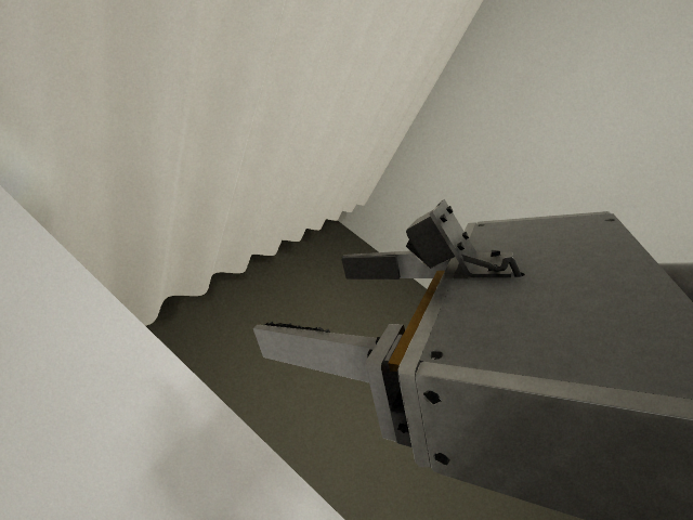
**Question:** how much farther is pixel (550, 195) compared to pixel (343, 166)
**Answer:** 0.298 m

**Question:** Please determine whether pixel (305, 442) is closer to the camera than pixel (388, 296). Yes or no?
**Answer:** yes

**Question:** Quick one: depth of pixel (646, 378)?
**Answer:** 0.077 m

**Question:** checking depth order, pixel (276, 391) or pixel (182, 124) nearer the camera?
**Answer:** pixel (182, 124)

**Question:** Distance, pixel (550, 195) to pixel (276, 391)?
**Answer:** 1.447 m

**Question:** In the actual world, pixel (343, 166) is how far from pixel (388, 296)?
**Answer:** 0.814 m

